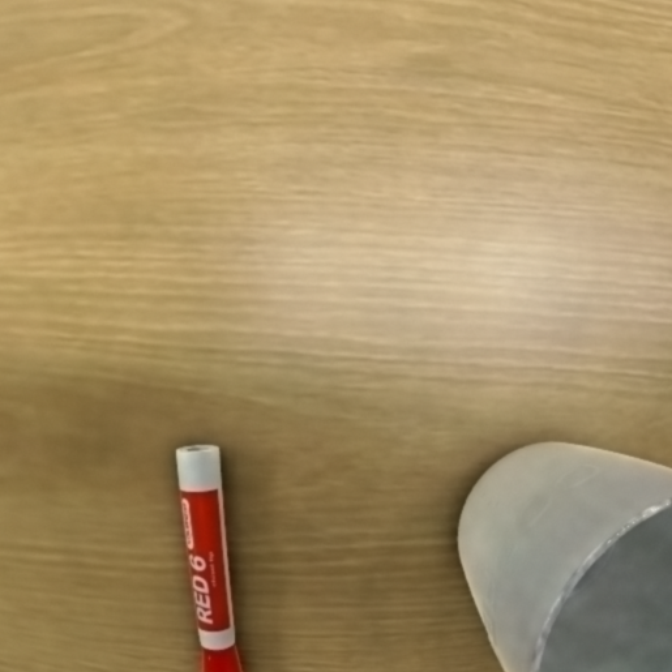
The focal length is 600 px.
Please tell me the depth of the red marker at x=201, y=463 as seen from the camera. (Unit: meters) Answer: About 0.233 meters from the camera.
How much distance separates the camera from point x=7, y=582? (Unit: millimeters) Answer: Point x=7, y=582 sits about 248 millimeters away.
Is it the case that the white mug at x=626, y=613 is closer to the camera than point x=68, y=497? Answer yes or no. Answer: Yes
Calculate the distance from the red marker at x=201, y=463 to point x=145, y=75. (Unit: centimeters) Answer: It comes to 17.9 centimeters.
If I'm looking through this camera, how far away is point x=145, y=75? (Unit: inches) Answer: 9.9 inches or so.
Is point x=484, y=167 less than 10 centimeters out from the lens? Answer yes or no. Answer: No
